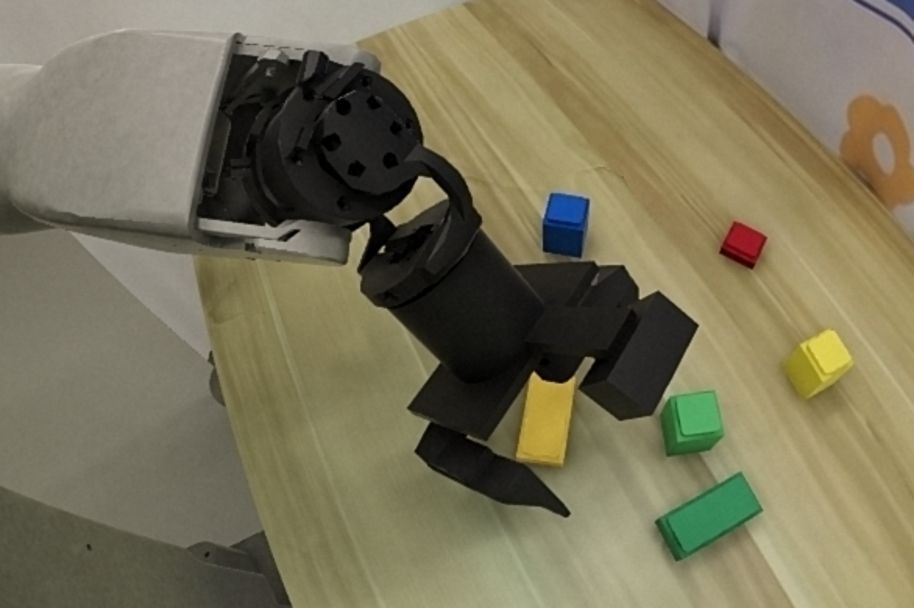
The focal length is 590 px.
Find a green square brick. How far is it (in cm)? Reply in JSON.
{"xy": [699, 426], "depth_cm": 34.5}
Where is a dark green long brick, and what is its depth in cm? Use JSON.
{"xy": [733, 509], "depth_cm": 33.3}
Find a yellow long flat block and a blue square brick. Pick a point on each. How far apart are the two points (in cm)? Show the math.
Yellow long flat block: at (535, 435), depth ≈ 38.2 cm
Blue square brick: at (566, 233), depth ≈ 44.4 cm
Difference across the image ≈ 14.2 cm
Depth difference = 44.4 - 38.2 = 6.2 cm
Straight-line distance = √(difference across the image² + depth difference²) = √(14.2² + 6.2²) = 15.5 cm
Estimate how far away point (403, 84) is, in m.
0.603
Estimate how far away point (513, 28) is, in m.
0.641
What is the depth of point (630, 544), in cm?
35.0
